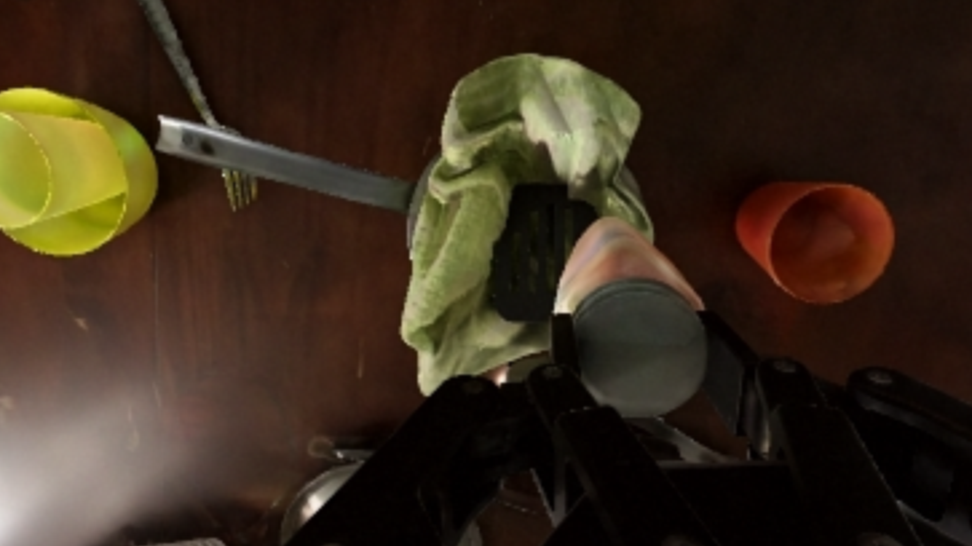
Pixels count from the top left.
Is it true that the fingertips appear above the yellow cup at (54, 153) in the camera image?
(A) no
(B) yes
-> A
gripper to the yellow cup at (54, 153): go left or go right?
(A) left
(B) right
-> A
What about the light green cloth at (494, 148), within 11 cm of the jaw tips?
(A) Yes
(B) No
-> B
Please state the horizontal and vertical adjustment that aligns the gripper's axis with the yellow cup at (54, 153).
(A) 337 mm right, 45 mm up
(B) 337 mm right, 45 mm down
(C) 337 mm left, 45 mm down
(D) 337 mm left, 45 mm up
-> D
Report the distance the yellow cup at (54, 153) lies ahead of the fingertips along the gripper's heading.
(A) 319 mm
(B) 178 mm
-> B
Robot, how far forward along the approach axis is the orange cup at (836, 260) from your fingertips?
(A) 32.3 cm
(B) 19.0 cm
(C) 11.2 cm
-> B
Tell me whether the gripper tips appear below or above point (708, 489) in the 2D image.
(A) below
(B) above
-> B
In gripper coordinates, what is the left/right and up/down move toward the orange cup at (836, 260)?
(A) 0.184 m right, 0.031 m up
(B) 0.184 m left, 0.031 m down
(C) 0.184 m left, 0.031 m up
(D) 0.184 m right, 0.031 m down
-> D
